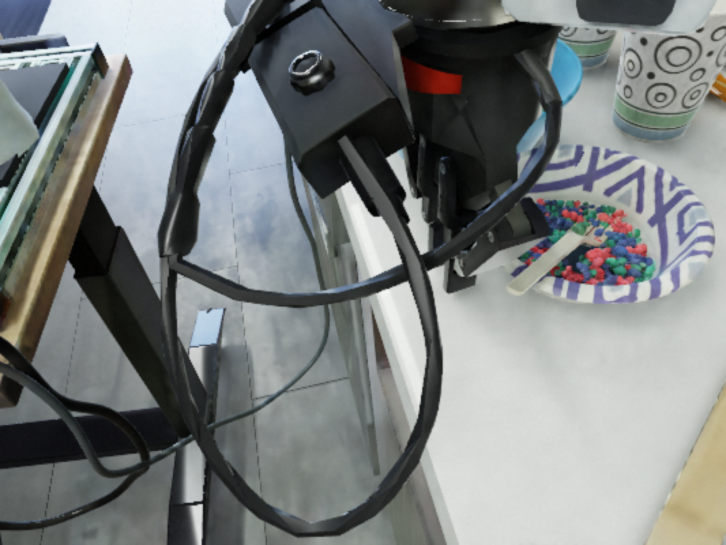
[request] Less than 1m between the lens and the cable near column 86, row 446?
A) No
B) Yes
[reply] B) Yes
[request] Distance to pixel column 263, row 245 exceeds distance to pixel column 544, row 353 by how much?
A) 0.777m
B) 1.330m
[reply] B) 1.330m
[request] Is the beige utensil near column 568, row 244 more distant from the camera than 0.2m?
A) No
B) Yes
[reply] B) Yes
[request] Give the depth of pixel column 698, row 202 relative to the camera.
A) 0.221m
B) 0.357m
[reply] B) 0.357m
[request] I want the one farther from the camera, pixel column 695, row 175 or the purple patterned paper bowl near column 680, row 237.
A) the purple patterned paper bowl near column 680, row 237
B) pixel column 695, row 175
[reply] B) pixel column 695, row 175
